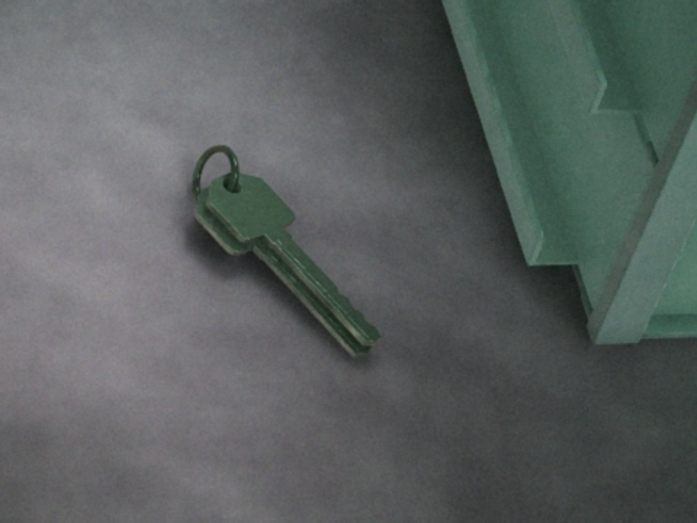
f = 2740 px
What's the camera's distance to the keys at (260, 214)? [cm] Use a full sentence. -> Seen from the camera, the keys at (260, 214) lie at a depth of 69.1 centimeters.
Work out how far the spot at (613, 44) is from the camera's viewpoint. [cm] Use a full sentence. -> Measured from the camera, the spot at (613, 44) is 68.4 centimeters away.
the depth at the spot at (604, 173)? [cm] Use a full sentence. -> In camera coordinates, the spot at (604, 173) has a depth of 69.4 centimeters.
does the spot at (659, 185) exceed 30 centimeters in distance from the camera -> yes
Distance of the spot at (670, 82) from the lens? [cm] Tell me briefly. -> The depth at the spot at (670, 82) is 65.5 centimeters.
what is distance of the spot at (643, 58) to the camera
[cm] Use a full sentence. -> The distance from the camera to the spot at (643, 58) is 66.9 centimeters.
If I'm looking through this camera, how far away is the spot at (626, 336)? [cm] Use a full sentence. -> The spot at (626, 336) has a depth from the camera of 69.9 centimeters.
